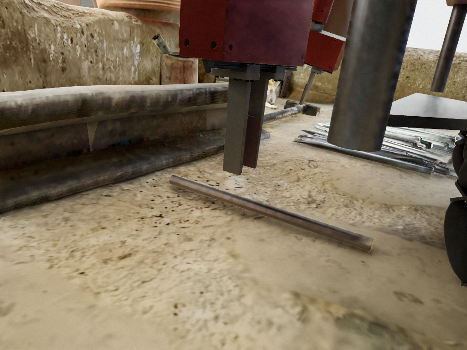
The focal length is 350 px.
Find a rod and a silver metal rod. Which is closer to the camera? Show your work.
Rod: at (403, 164), depth ≈ 54.8 cm
Silver metal rod: at (315, 227), depth ≈ 32.9 cm
Comparison: 32.9 < 54.8
Closer to the camera: silver metal rod
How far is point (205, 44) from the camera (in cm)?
26.0
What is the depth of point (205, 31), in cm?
25.7
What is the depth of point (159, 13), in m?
1.01
